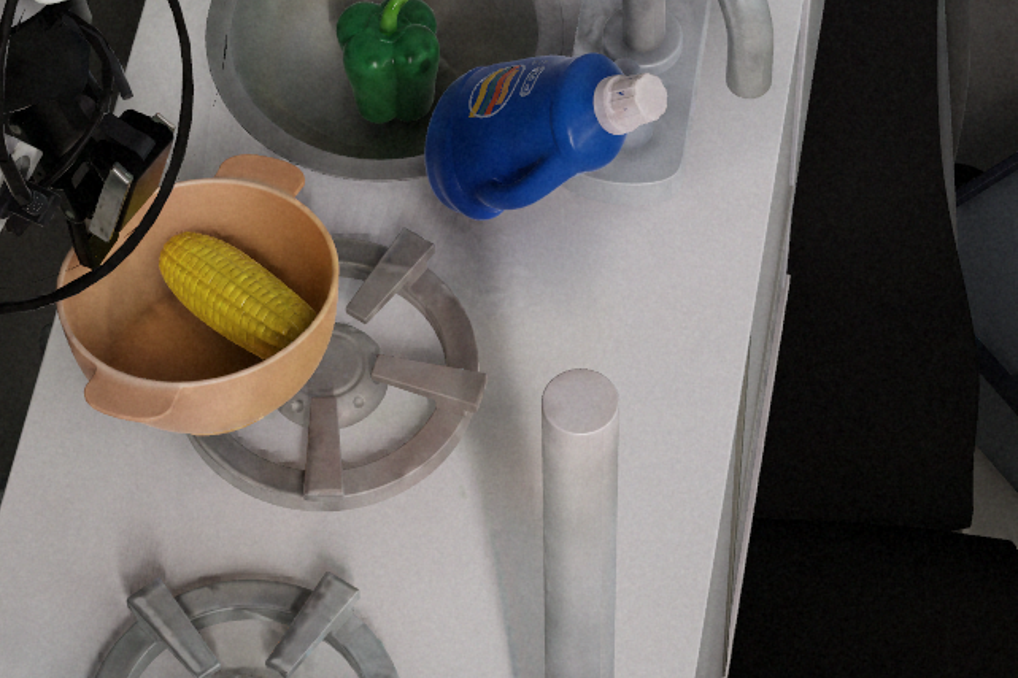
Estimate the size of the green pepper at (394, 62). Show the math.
Physical size ≈ 5.8 cm
Edge pixels: (380, 3), (408, 120)
Apparent size = √((408 − 380)² + (120 − 3)²) = 120 px
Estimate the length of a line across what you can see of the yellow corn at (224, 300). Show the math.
Physical size ≈ 3.4 cm
Edge pixels: (206, 325), (255, 260)
Apparent size = √((255 − 206)² + (325 − 260)²) = 81 px
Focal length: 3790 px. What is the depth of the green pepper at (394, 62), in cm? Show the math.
Distance from the camera = focal length × physical size / apparent size = 3790 × 5.8 / 120 = 183.2 cm
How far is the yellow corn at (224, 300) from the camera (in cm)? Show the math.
Distance from the camera = focal length × physical size / apparent size = 3790 × 3.4 / 81 = 159.1 cm
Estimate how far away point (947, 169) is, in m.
2.218
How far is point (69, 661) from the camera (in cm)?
156.9
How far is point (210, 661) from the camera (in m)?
1.543
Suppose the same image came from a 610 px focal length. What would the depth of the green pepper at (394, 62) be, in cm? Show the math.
Distance from the camera = focal length × physical size / apparent size = 610 × 5.8 / 120 = 29.5 cm
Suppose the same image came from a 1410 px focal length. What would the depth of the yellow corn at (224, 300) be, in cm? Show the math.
Distance from the camera = focal length × physical size / apparent size = 1410 × 3.4 / 81 = 59.2 cm
